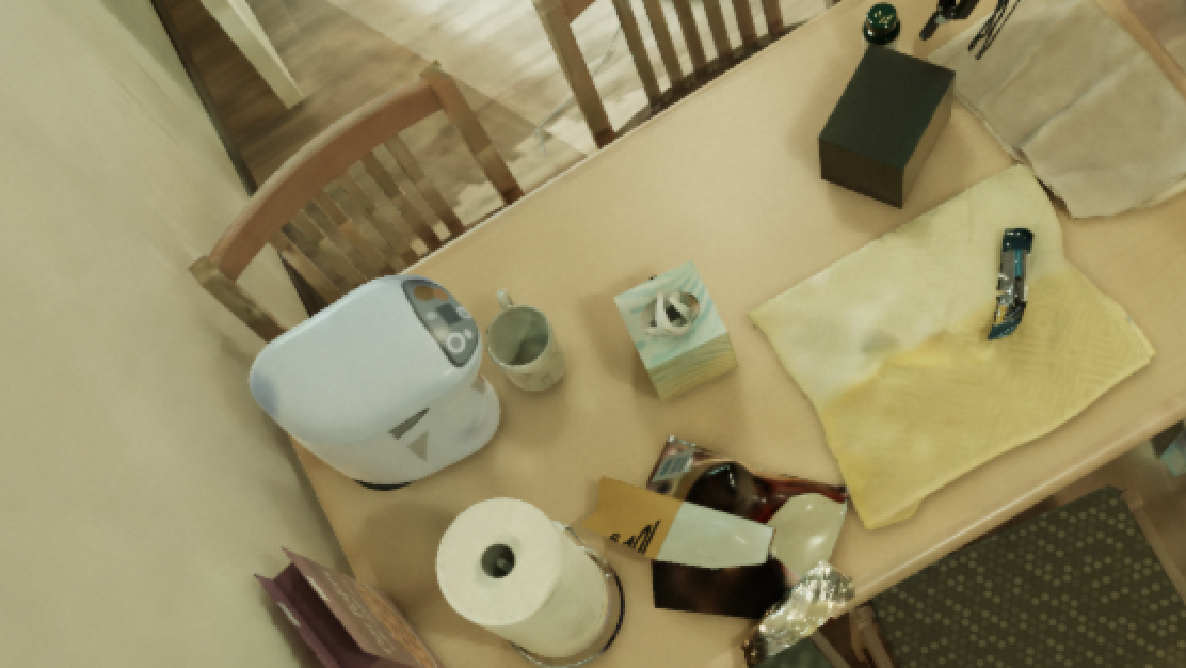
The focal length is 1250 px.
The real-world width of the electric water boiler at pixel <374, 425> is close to 0.3m.
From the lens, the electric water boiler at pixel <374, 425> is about 1.5m away.
